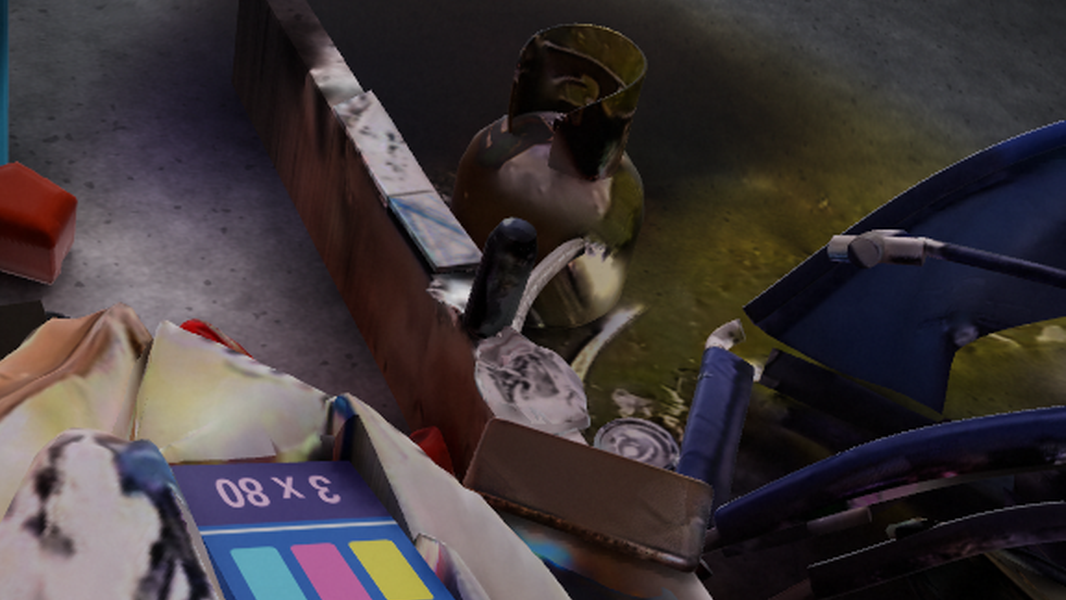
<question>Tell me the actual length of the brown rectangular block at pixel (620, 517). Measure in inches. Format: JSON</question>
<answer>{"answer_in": 6.5}</answer>
